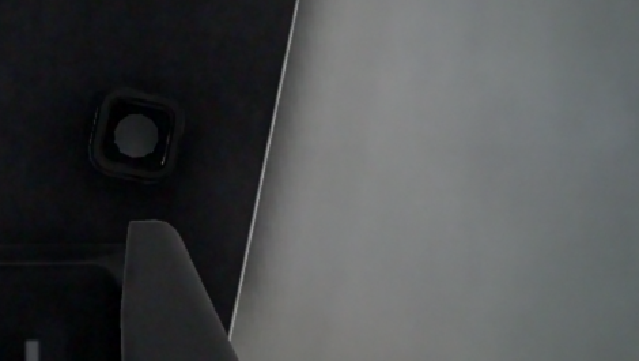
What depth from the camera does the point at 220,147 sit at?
15.6 cm

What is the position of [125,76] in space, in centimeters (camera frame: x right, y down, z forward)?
(-1.9, -1.0, 15.6)

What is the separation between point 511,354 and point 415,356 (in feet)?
0.036

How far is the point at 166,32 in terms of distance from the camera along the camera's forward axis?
6.16 inches

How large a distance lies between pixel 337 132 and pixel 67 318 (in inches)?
2.57

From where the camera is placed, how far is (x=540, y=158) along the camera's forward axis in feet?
0.587

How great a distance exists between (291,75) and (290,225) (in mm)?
17

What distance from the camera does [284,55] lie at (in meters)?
0.158

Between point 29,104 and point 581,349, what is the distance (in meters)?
0.068

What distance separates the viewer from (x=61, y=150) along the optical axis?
0.155 m

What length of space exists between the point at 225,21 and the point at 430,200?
0.113ft

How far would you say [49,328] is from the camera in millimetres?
115

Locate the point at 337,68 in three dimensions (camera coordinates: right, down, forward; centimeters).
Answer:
(0.2, -1.2, 17.6)

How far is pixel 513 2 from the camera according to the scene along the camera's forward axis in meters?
0.179

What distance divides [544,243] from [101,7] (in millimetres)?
57

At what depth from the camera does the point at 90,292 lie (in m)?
0.116

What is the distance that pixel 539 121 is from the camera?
0.588 feet

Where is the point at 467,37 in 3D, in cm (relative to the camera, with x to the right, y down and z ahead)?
(1.6, -1.6, 17.8)
